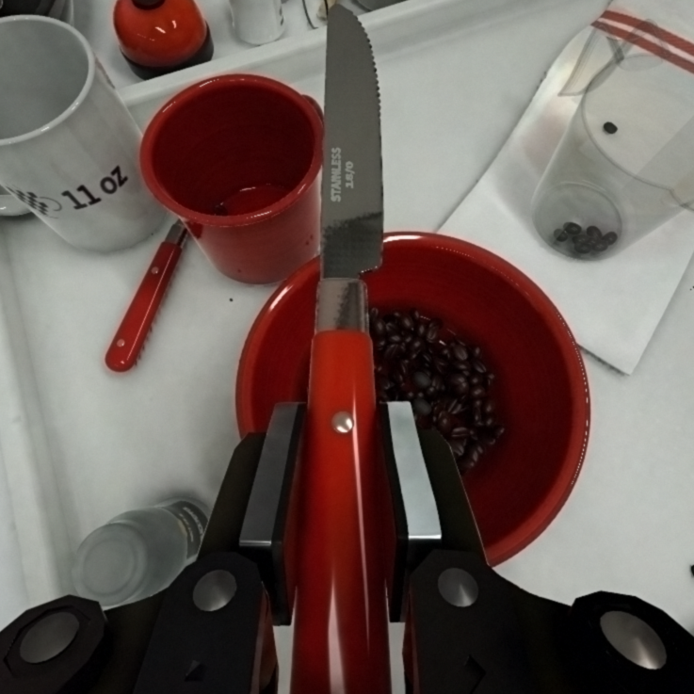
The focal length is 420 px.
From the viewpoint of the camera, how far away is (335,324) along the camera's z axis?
0.316 feet

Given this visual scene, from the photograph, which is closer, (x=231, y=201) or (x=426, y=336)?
(x=426, y=336)

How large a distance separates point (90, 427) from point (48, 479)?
0.033m

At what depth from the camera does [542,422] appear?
0.210 m

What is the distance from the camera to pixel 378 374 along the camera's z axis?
0.246 metres

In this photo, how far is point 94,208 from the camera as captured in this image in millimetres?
240

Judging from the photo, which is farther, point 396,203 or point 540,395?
point 396,203

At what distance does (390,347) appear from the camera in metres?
0.239

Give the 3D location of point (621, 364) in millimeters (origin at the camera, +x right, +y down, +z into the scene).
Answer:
(163, 11, 252)

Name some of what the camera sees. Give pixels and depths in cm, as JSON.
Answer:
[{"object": "red handled utensil", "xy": [347, 666], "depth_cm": 6.9}, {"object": "clear plastic container", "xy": [640, 159], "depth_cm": 26.0}]

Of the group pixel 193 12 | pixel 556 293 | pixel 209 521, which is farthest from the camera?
pixel 193 12

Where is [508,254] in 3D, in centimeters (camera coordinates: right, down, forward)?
(10.4, -6.0, 27.4)

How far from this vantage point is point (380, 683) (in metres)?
0.070

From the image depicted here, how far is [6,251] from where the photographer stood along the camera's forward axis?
0.884 ft

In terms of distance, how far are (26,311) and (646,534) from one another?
38.2cm

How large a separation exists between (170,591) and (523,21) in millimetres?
444

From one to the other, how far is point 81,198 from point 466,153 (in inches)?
9.75

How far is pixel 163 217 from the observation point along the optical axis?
28.4cm
